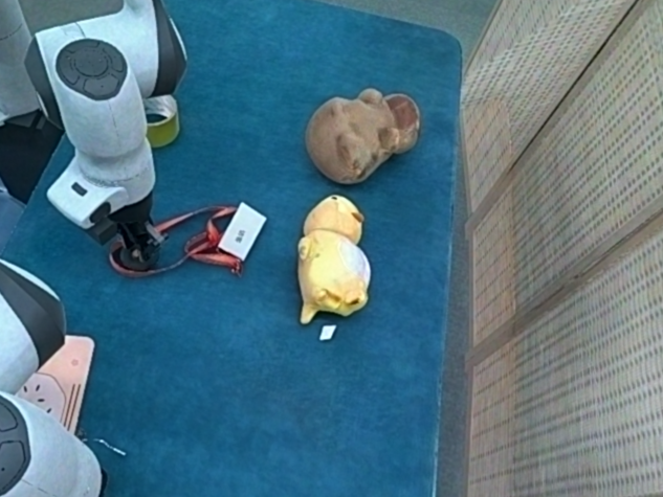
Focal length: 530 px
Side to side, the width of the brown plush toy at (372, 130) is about 12.9 cm.
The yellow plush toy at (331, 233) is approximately 10.3 cm in width.
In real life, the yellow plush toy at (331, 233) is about 18.8 cm long.
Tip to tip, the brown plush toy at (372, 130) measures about 20.6 cm.
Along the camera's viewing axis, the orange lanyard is 88.6 cm out.
